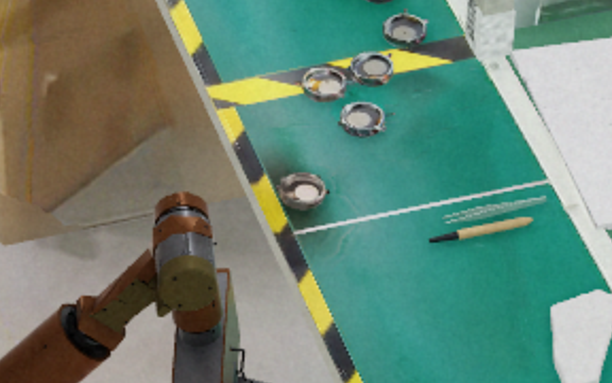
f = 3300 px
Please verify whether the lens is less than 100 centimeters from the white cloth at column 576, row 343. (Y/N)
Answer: N.
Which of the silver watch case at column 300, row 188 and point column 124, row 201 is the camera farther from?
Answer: Point column 124, row 201.
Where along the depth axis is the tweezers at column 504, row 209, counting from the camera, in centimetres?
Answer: Approx. 341 centimeters.
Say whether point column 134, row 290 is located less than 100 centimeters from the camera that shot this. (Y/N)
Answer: N.
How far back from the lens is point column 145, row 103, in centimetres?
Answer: Approx. 437 centimeters.
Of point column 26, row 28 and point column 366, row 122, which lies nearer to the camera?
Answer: Point column 366, row 122.
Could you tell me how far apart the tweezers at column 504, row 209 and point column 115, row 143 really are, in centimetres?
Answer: Approx. 110 centimeters.
